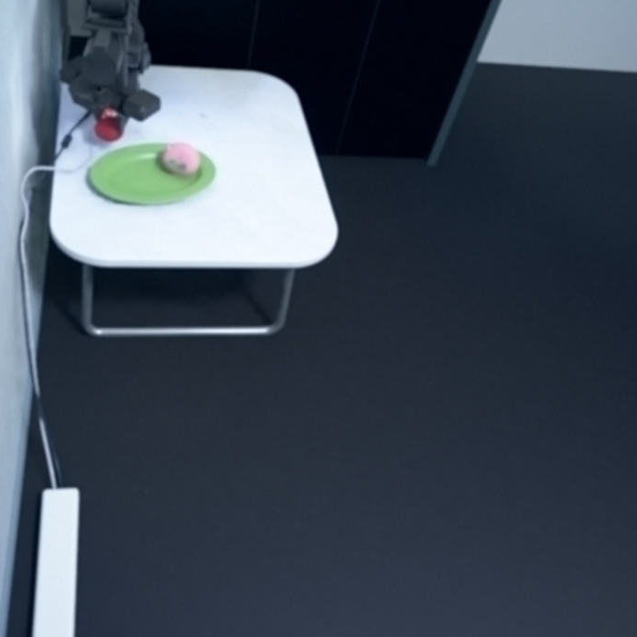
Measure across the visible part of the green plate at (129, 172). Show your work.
True size ≈ 22.7 cm
Opposite edges: (90, 173), (216, 173)
Apparent size = 216 − 90 = 126 px
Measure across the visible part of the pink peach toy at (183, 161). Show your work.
True size ≈ 6.5 cm
Opposite edges: (168, 146), (194, 172)
Apparent size = √((194 − 168)² + (172 − 146)²) = 37 px
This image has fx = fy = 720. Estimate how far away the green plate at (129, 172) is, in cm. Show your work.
Depth = focal length × true size / apparent size = 720 × 22.7 / 126 = 129.7 cm
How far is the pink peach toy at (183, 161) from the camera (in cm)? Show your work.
Depth = focal length × true size / apparent size = 720 × 6.5 / 37 = 126.5 cm
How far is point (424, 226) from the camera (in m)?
1.850
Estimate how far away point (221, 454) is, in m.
1.317
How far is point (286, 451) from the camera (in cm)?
134.0
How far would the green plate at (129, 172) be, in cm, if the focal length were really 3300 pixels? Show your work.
Depth = focal length × true size / apparent size = 3300 × 22.7 / 126 = 594.5 cm
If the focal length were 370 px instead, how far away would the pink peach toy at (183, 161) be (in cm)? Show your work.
Depth = focal length × true size / apparent size = 370 × 6.5 / 37 = 65.0 cm
